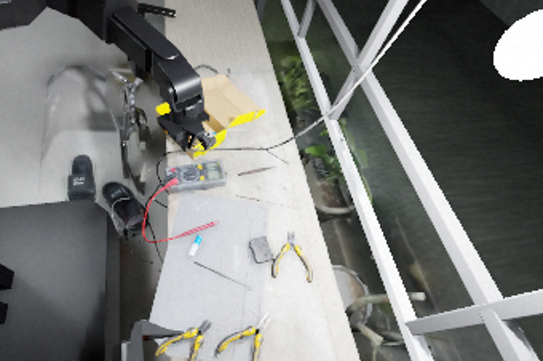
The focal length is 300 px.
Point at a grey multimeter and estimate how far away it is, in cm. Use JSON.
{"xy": [192, 173], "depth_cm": 75.7}
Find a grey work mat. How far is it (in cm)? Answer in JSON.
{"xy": [171, 309], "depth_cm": 61.7}
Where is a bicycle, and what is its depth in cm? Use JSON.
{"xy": [130, 101], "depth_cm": 114.5}
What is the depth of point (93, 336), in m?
0.837
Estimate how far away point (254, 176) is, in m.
0.827
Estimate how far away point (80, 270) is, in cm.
92.6
